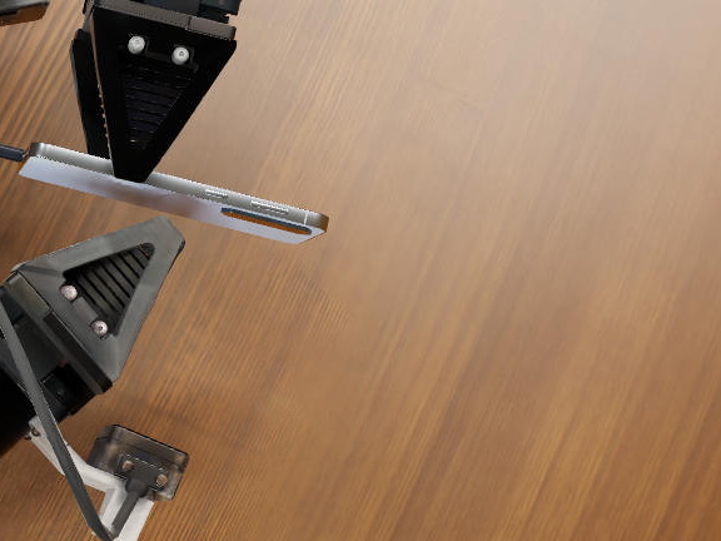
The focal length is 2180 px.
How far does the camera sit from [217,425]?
1218 mm

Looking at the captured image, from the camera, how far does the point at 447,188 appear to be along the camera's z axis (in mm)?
1255

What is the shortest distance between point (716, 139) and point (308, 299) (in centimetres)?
25.8

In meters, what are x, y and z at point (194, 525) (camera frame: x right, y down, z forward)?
(-0.092, 0.141, 1.206)

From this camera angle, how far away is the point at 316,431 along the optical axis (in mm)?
1222

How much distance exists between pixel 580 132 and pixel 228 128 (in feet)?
0.671

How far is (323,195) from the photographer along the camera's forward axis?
4.096ft

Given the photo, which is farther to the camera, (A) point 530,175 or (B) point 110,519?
(A) point 530,175

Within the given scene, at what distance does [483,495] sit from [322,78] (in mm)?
257

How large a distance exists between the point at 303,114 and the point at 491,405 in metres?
0.199

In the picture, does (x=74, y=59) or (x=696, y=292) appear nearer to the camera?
(x=74, y=59)

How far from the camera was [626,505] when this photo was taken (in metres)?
1.228

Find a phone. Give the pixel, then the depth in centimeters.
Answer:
[199,198], 103.0 centimeters

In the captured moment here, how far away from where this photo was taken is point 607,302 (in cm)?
125.0

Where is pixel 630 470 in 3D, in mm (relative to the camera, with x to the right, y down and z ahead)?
(152, 113, 1232)

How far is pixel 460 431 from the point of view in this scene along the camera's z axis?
4.031 feet

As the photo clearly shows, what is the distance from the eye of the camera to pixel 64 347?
0.973 m
